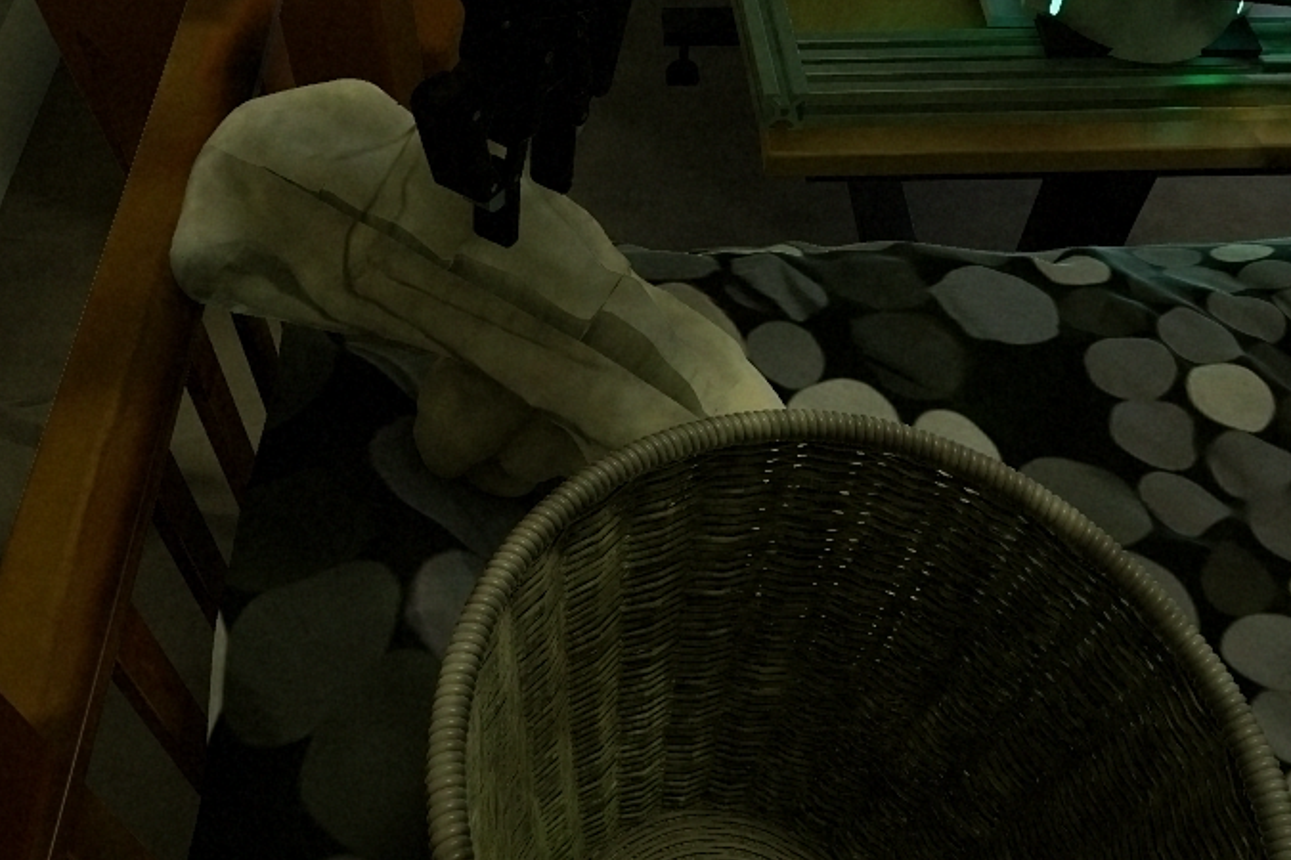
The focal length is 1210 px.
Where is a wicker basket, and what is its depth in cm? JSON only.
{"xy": [559, 595], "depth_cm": 47.1}
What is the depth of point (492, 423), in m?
0.676
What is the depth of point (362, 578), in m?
0.638
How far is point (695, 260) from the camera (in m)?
0.872
